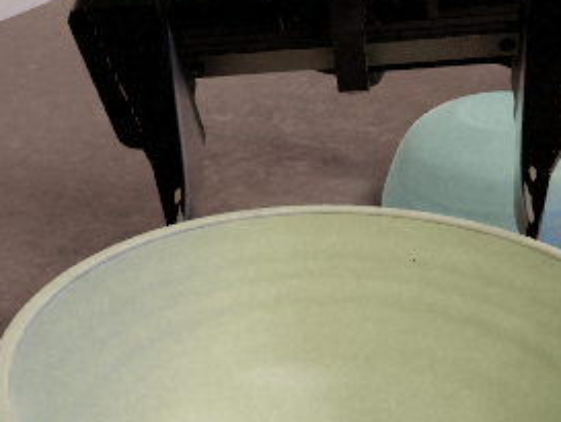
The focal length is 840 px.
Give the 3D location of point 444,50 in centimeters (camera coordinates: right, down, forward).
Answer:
(5.3, -5.1, 26.4)

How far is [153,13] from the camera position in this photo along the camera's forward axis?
0.807ft

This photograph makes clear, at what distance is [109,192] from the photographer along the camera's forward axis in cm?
51.5

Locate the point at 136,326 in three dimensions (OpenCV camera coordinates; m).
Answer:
(-0.035, 0.028, 0.206)

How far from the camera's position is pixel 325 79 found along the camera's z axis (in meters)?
0.659

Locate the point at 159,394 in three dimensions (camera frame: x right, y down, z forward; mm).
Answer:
(-29, 45, 208)

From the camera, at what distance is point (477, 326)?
216 mm

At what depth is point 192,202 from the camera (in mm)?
235

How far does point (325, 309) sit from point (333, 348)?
1.1cm

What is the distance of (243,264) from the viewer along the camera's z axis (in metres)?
0.225

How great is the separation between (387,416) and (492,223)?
205 mm

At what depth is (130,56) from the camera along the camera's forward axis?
0.248 metres

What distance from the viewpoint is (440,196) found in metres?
0.415

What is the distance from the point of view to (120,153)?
0.564 metres
